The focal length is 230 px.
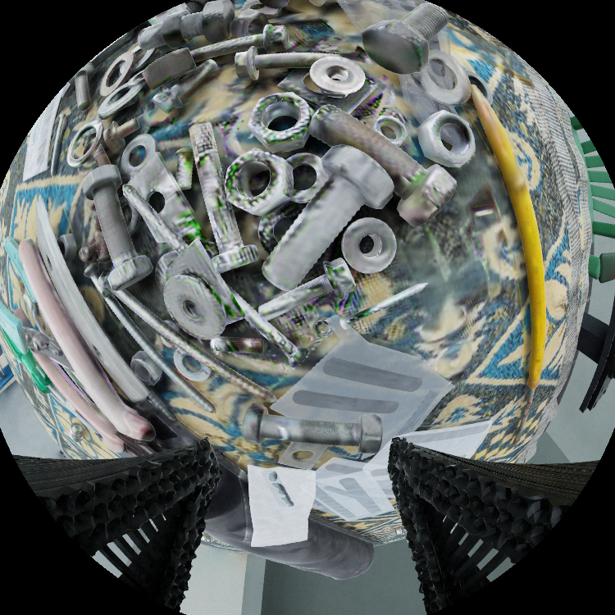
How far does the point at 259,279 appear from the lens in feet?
0.235

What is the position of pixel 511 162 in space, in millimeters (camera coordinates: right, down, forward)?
(74, -53, 46)

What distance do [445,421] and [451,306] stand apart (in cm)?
6.9

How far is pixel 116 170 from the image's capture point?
49 mm

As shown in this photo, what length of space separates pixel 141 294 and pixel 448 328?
0.402 feet

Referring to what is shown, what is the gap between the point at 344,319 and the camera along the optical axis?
73 millimetres

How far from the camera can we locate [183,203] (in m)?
0.056

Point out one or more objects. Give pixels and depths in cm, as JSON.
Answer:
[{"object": "pliers", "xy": [94, 379], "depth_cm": 7.2}, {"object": "wide flat washer", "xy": [197, 288], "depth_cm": 6.0}, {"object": "dark grey bolt", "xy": [290, 427], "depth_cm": 7.7}, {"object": "yellow stick", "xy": [516, 179], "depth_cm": 4.9}, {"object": "large hex bolt", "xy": [289, 261], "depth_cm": 5.6}]

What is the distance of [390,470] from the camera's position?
2.45 inches

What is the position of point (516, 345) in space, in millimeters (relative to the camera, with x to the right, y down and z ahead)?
(108, 20, 81)

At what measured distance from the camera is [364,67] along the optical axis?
0.045 metres

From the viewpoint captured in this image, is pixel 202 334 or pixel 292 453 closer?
pixel 202 334

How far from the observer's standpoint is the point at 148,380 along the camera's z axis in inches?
3.08

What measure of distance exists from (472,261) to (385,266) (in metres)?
0.040

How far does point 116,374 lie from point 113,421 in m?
0.036

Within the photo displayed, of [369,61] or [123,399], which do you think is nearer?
[369,61]

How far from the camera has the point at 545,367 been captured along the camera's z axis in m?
0.089

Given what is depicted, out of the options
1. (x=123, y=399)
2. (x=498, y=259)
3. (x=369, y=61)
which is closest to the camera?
(x=369, y=61)
